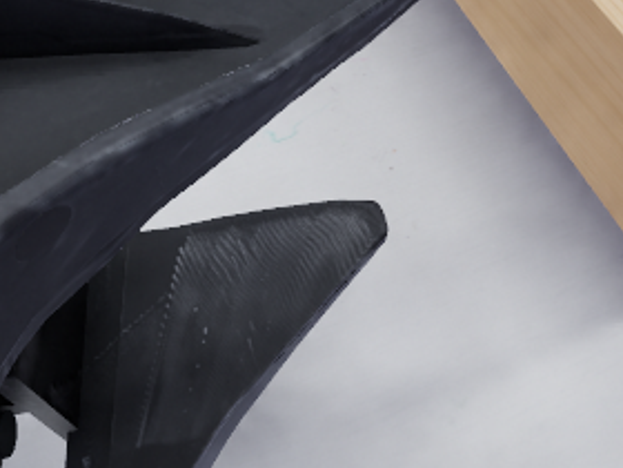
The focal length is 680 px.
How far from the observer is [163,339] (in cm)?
17.6

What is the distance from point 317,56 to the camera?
9.7 cm

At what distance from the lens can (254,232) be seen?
0.188 m

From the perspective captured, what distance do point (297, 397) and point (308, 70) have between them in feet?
0.589

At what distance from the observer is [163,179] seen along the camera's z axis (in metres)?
0.087

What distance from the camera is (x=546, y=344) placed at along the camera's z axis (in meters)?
0.255

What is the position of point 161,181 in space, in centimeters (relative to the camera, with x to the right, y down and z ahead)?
(-1.8, -0.7, 8.7)

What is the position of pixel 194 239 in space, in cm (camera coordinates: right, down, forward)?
(-3.1, 0.1, 18.9)

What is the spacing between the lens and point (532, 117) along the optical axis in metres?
0.309

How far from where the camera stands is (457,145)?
30.5cm

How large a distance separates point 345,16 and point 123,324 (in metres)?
0.110

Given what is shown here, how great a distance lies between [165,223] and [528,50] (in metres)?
0.180

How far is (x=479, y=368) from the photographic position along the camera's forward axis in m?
0.254

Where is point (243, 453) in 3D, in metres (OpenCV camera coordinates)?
(-0.022, 0.075, 0.249)

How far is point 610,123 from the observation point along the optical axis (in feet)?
0.496

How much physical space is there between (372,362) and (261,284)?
94mm

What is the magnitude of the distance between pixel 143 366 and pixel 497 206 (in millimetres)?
172
